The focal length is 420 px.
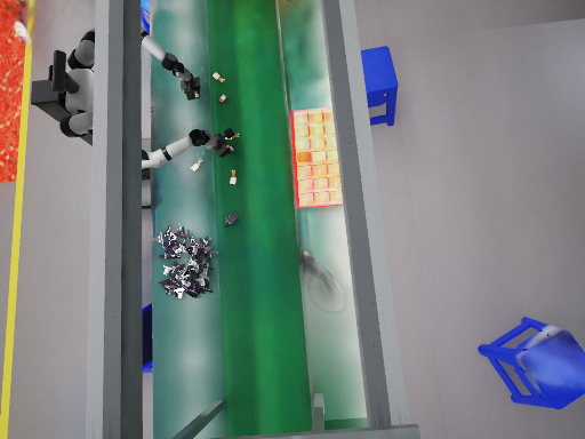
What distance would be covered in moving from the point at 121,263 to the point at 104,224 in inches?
6.41

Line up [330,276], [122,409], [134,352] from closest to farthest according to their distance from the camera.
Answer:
[122,409] → [134,352] → [330,276]

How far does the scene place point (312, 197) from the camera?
2.129 meters

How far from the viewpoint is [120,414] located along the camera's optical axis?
1.391 metres

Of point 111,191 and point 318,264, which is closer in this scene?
point 111,191

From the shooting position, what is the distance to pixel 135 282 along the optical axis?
1598mm

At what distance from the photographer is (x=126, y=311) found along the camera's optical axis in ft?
4.924

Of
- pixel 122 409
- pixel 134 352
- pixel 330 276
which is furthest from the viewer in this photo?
pixel 330 276

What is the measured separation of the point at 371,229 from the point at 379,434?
25.76 inches

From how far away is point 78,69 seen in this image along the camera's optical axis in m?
1.850

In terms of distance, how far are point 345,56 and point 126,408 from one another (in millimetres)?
1505

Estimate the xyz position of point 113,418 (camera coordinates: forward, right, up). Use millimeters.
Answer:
(1389, -594, -662)

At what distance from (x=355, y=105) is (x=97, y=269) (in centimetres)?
111.8

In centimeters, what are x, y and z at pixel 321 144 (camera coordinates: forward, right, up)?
(218.6, 15.2, 39.1)

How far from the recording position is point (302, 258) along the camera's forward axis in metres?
2.076

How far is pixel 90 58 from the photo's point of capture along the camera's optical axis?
1.804 m

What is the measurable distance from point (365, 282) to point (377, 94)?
1530mm

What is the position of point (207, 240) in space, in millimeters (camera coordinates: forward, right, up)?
(2115, -431, -107)

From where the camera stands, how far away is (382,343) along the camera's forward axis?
1.383 meters

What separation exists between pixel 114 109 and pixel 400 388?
1456 millimetres

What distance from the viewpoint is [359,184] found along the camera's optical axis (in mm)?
1503

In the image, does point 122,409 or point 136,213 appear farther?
point 136,213
